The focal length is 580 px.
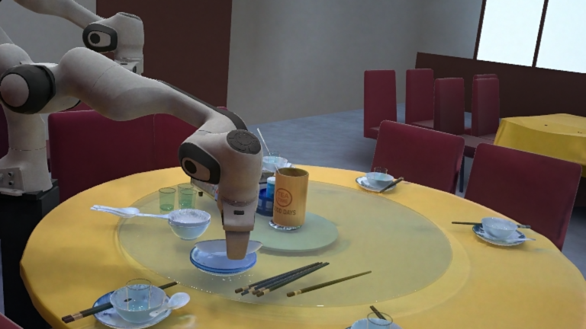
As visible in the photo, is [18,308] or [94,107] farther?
[18,308]

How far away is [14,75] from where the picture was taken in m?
1.18

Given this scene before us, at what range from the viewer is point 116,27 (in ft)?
5.75

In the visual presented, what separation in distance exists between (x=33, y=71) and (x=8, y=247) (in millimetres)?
961

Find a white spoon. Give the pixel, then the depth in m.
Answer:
(127,212), 1.688 m

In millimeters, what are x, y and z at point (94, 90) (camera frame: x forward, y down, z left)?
(1193, -153, 407)

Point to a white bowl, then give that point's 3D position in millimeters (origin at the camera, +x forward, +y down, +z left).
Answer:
(181, 217), at (1617, 148, 309)

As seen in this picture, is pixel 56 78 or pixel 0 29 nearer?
pixel 56 78

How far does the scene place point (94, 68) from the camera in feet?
3.93

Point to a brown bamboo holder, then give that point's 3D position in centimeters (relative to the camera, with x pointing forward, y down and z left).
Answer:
(288,184), at (168.3, 5.9, 1.4)

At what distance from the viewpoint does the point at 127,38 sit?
1.76 meters

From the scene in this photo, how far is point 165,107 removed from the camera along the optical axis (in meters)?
1.28

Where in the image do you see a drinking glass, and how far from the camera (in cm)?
[137,300], 118.5 cm

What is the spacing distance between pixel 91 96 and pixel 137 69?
613mm

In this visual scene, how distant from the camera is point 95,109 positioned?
4.009 ft

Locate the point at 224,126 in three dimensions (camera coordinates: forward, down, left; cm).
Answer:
(123.1, -8.2, 14.5)

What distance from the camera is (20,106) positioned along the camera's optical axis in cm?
118.6

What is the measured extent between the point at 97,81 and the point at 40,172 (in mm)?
839

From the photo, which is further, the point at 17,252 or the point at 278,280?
the point at 17,252

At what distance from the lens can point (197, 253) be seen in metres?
1.44

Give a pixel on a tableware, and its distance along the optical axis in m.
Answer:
(485, 237), 1.853 m

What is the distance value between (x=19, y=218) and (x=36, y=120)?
0.33 m
